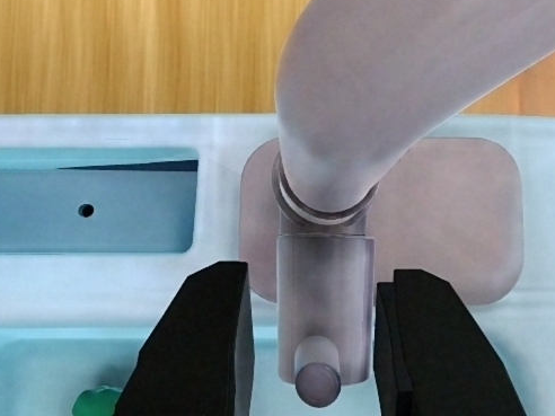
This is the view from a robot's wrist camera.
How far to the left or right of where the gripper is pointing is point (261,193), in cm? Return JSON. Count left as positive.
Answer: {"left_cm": 2}
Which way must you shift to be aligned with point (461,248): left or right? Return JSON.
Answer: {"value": "right"}
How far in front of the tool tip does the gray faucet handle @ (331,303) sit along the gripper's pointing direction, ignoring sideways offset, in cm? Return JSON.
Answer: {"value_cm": 2}
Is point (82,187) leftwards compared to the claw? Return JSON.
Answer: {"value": true}
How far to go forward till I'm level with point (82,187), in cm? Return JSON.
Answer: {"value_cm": 11}
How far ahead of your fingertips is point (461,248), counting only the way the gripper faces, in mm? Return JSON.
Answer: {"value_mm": 62}
